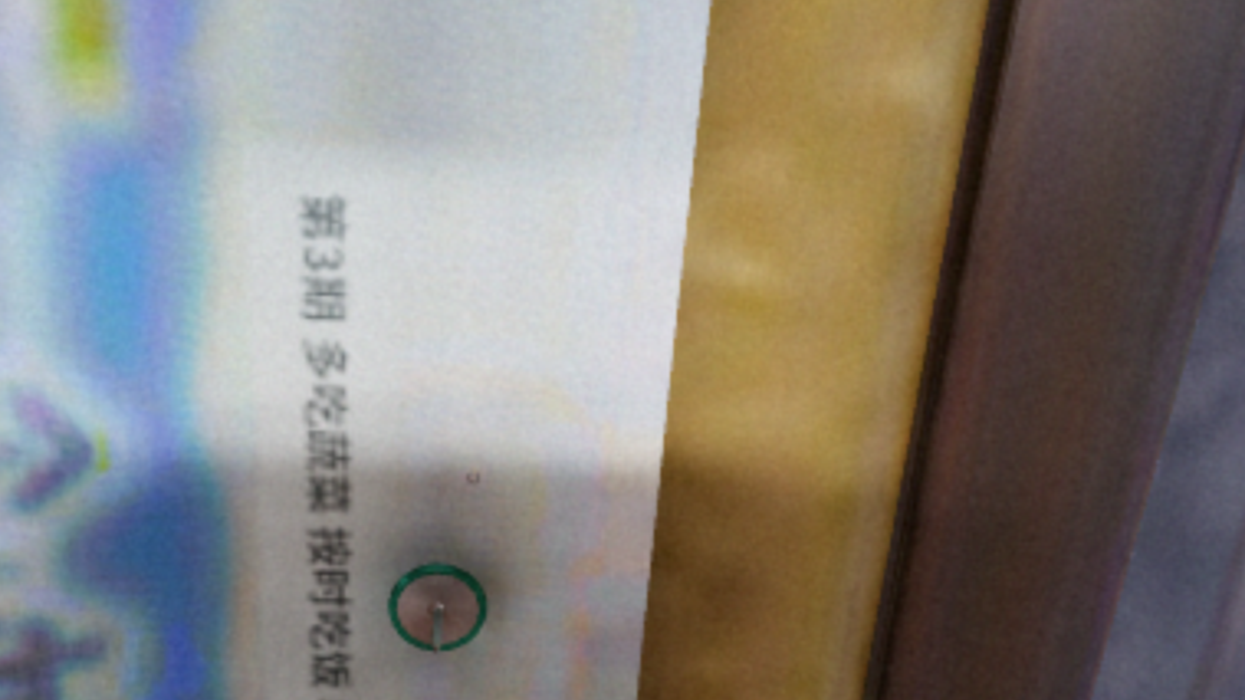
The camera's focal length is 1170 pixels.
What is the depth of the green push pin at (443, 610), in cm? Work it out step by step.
True span ~ 1.1 cm
Edge pixels: (394, 585), (478, 628)
Span in the image = sqrt((478 - 394)**2 + (628 - 585)**2) = 94 px
Distance = focal length * true span / span in the image = 1170 * 1.1 / 94 = 13.7 cm
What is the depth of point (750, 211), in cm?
11.7
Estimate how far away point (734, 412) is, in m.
0.126
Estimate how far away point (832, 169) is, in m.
0.116
